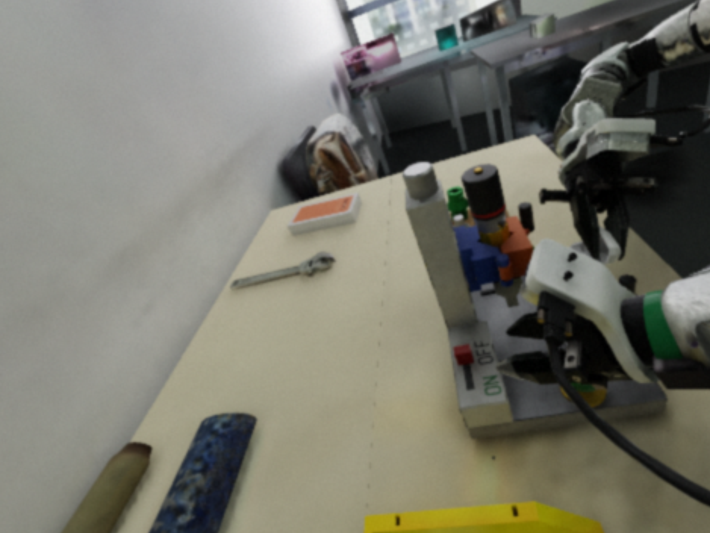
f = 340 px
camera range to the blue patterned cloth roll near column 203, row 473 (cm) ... 43.4
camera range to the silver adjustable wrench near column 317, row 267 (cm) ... 72.1
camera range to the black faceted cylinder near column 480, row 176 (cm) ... 29.6
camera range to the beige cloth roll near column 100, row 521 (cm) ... 45.9
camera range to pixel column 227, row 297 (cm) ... 79.4
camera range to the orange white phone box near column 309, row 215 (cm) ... 88.9
